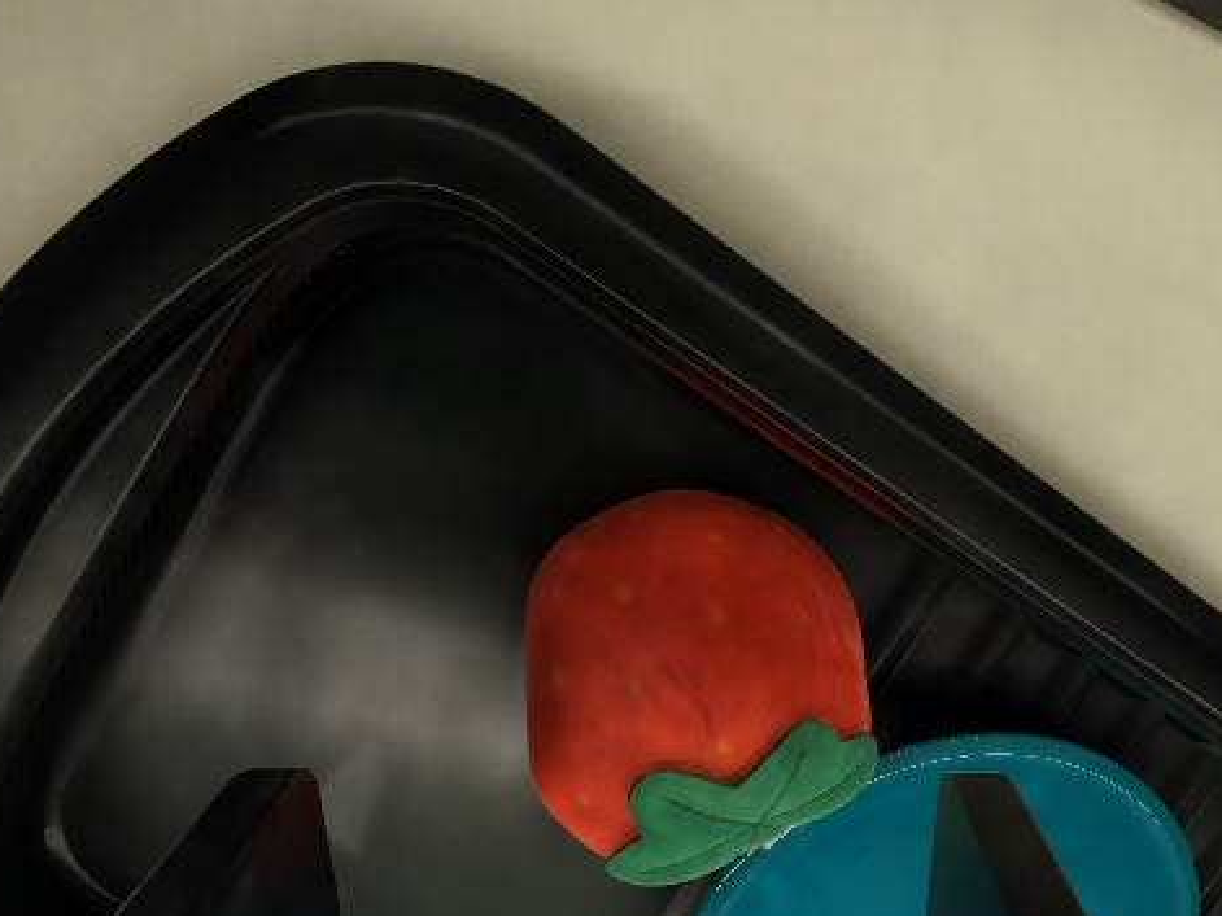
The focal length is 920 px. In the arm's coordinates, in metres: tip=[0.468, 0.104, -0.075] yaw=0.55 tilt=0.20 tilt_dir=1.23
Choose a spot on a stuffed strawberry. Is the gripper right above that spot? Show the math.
Stuffed strawberry: at (673, 761)
Where the gripper would land: (622, 757)
Offset right in the picture ~ 0.006 m
Offset up in the picture ~ 0.000 m
Picture right, in the arm's axes = (cos(yaw), sin(yaw)) = (cos(0.55), sin(0.55)) = (0.853, 0.523)
Picture up, in the arm's axes = (-sin(yaw), cos(yaw)) = (-0.523, 0.853)
Move = offset right * picture right + offset up * picture up = 0.006 * (0.853, 0.523) + 0.000 * (-0.523, 0.853) = (0.005, 0.003) m
Goal = tip + move = (0.468, 0.104) + (0.005, 0.003) = (0.473, 0.107) m
Length of the move = sqrt(0.005**2 + 0.003**2) = 0.006 m
Lined up (within 0.02 m)? 0.006 < 0.02, so yes
